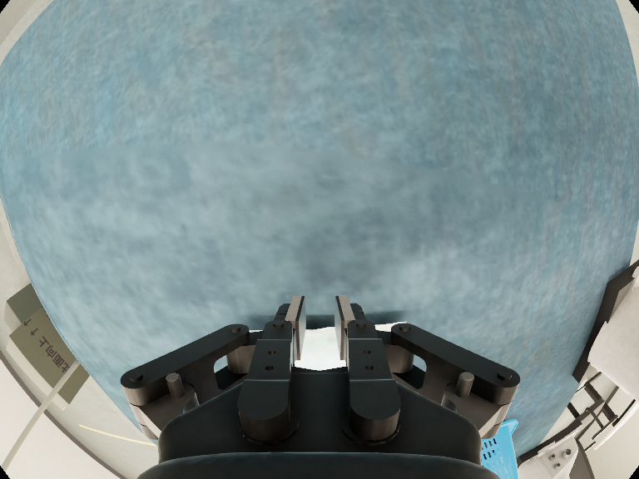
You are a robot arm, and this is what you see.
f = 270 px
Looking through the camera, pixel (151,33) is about 110 mm away.
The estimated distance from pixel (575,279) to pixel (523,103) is 184 mm.
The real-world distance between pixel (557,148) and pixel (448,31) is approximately 118 mm.
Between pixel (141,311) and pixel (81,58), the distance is 203 mm.
